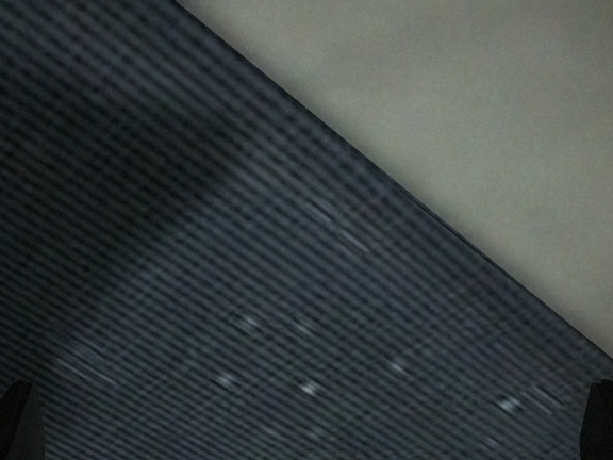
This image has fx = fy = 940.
Q: How far away from the viewer does the surface at (435, 328) sit (m)?
A: The surface at (435, 328) appears at a camera distance of 0.209 metres.
Q: How much distance lies between the surface at (435, 328) and the surface at (499, 263), point to point (m)?
A: Measured point to point, the surface at (435, 328) and the surface at (499, 263) are 0.021 metres apart.
Q: Looking at this photo, what's the depth of the surface at (533, 343) (m)?
A: The depth of the surface at (533, 343) is 0.210 metres.
Q: Which is closer to the camera if you compare the surface at (433, 429) and the surface at (38, 127)?
A: Comparing the surface at (433, 429) and the surface at (38, 127), the smaller distance from the camera belongs to the surface at (38, 127).
Q: I need the actual distance from the surface at (533, 343) to the surface at (38, 127), not the on-screen one. I need it in m.
A: The distance from the surface at (533, 343) to the surface at (38, 127) is 0.116 metres.
